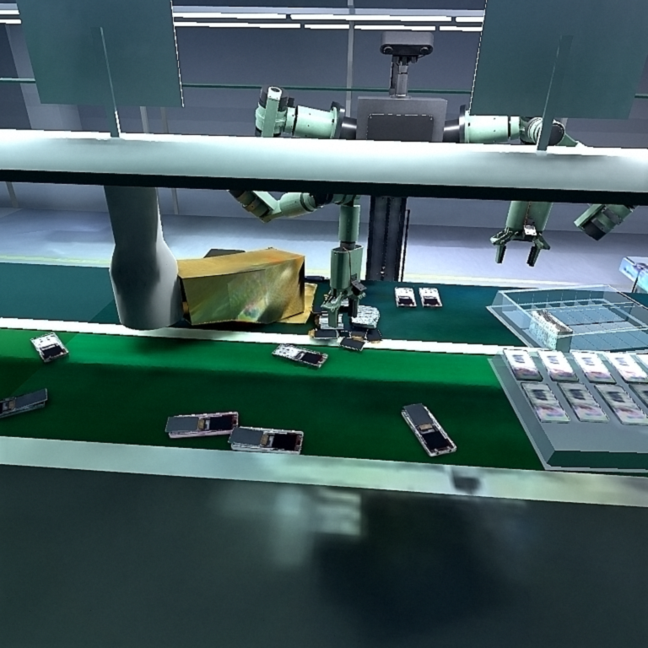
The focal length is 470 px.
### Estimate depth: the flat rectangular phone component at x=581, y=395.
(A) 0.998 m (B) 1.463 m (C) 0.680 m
A

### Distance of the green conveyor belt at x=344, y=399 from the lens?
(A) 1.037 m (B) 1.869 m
A

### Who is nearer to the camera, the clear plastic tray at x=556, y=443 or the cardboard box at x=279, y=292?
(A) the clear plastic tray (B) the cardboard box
A

